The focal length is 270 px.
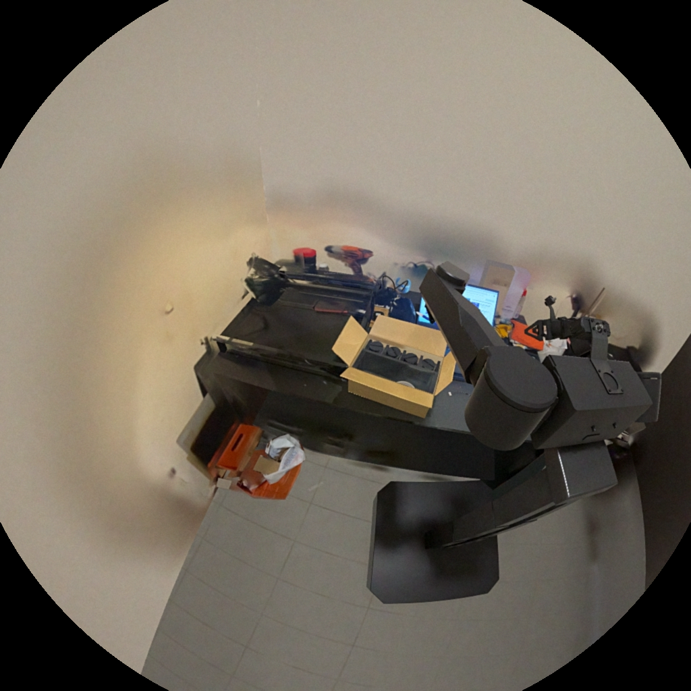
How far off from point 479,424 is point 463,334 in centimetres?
16.7

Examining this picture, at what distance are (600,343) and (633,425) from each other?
1.645m

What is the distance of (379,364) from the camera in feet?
3.090

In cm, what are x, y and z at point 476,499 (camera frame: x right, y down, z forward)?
(65.0, 76.3, 106.0)

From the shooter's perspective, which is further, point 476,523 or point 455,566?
point 455,566

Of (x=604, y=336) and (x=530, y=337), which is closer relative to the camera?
(x=604, y=336)

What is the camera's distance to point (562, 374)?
12.20 inches

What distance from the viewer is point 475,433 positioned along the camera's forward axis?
35.4cm

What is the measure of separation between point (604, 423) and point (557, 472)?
12.0 centimetres

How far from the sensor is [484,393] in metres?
0.330

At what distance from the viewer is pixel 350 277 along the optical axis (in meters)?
1.373

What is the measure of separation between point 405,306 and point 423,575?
1.238 m

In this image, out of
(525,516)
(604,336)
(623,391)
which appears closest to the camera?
(623,391)

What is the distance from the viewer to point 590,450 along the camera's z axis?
321 millimetres

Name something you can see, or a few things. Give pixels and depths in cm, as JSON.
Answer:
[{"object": "white printed plastic bag", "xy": [286, 447], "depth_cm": 120.7}, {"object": "brown cardboard box", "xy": [366, 389], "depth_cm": 88.5}, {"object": "orange drill", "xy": [353, 254], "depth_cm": 133.0}]

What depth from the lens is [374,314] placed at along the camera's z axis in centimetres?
117.3

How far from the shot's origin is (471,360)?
40.4 centimetres

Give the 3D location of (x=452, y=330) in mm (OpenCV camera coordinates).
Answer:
(203, -27, 479)
